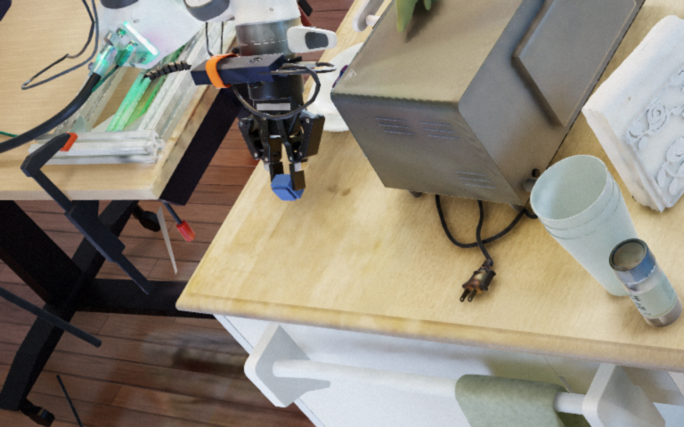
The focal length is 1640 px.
depth of the power cord at (482, 279)
No need to be exact.

In camera coordinates, the power cord at (482, 279) has a depth of 1.9 m.

depth of the jar at (647, 278)
No need to be exact.

In camera coordinates, the jar at (647, 278) has a depth of 1.7 m.

depth of the white rose-pattern holder at (679, 145)
No need to be exact.

In camera coordinates, the white rose-pattern holder at (679, 145) has a depth of 1.8 m.

depth of the blue block at (282, 191)
No need to be exact.

In camera coordinates, the blue block at (282, 191) has a depth of 2.2 m.

depth of the teal cup at (551, 194)
No need to be exact.

In camera coordinates, the teal cup at (551, 194) has a depth of 1.8 m.

